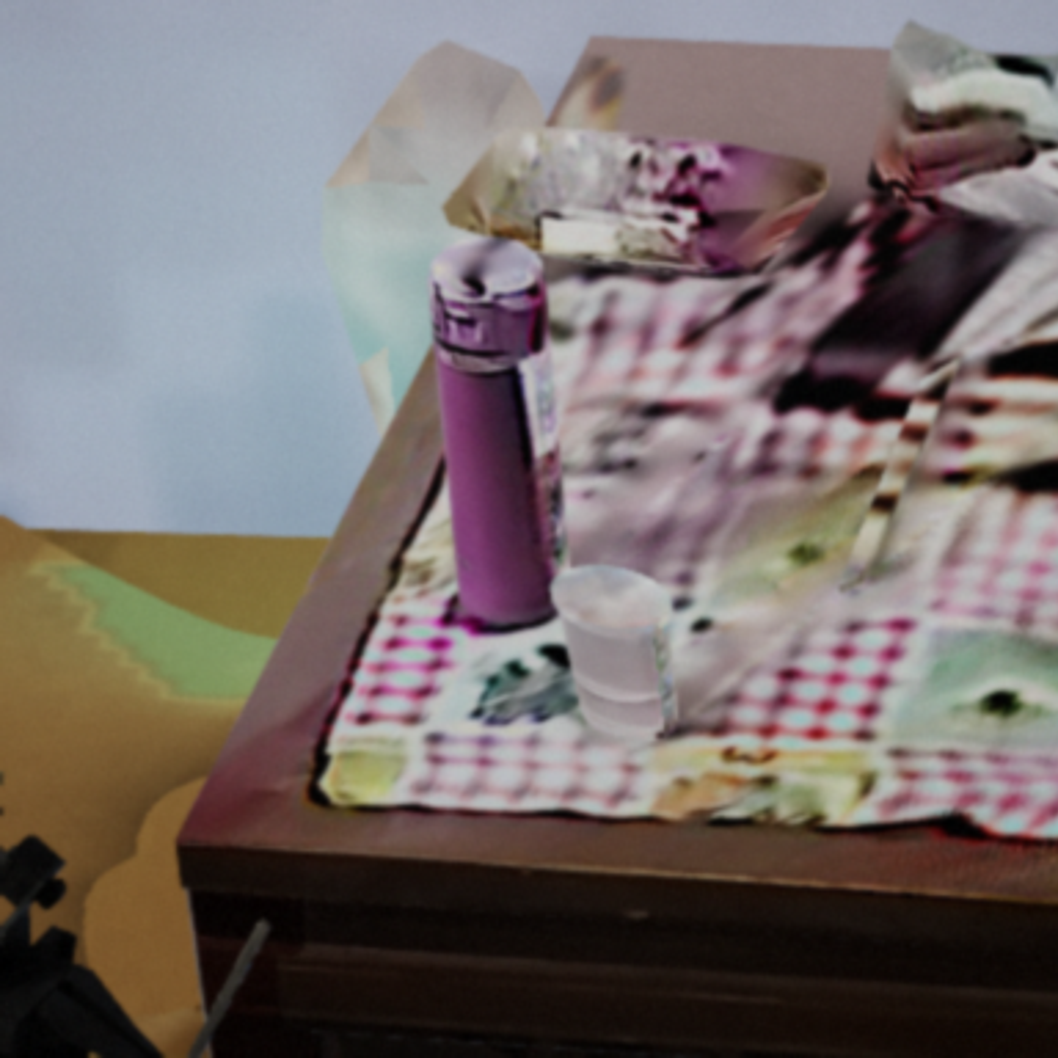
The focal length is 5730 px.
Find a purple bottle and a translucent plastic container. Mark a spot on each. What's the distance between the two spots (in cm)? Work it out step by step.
Purple bottle: pixel (502, 513), depth ≈ 326.0 cm
Translucent plastic container: pixel (618, 621), depth ≈ 313.5 cm
Offset across the image ≈ 9.0 cm
Depth offset = 326.0 − 313.5 = 12.5 cm
Distance = √(offset across the image² + depth offset²) = √(9.0² + 12.5²) = 15.4 cm
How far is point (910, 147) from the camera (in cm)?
366.1
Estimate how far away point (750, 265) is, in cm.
361.8
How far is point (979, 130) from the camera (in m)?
3.643
